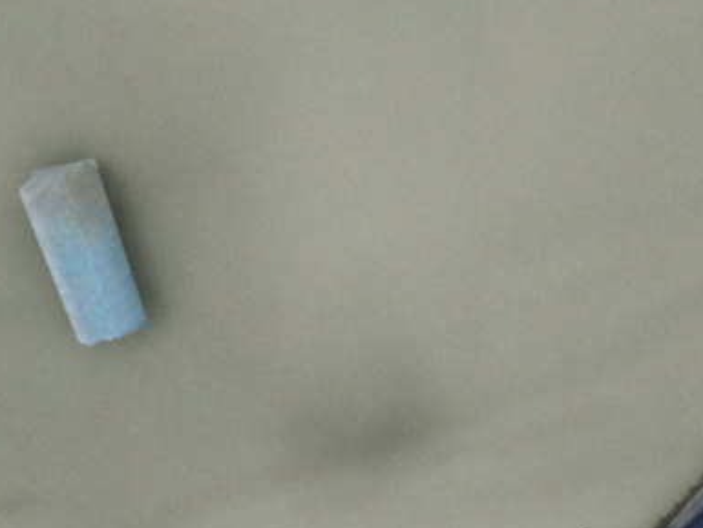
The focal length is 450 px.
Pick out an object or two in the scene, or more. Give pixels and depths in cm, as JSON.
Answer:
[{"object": "small light blue block", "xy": [106, 276], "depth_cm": 11.2}]

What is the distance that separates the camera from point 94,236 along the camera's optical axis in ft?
0.356

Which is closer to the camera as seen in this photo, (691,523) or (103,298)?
(103,298)

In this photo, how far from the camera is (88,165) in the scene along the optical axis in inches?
4.30

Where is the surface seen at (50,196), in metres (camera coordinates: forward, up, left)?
(0.101, 0.016, 0.071)

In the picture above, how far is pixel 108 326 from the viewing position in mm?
114

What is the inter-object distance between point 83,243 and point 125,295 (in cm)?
1.8

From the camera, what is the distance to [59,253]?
0.106 m

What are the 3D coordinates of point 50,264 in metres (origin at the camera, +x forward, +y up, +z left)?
(0.106, 0.000, 0.074)

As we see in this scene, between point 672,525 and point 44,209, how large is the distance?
0.229 meters

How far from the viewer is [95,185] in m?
0.110

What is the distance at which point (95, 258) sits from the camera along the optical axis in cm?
10.9

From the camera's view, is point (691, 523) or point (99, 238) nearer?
point (99, 238)

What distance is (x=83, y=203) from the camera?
10.6 cm

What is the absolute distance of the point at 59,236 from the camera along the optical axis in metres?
0.105

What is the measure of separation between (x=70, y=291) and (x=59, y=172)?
0.029 meters

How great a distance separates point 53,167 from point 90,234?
0.066ft
